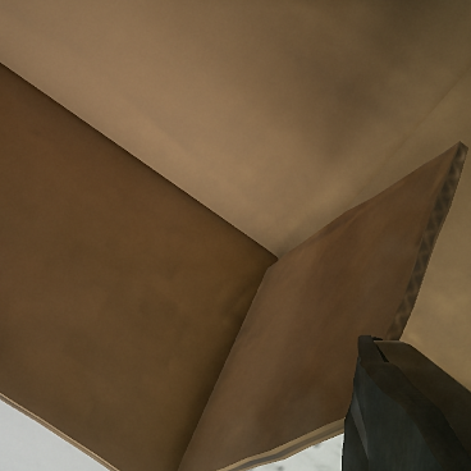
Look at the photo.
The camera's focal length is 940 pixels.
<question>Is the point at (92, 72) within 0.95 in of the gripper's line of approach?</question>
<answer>Yes.</answer>
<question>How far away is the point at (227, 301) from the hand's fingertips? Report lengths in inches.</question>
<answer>2.4</answer>
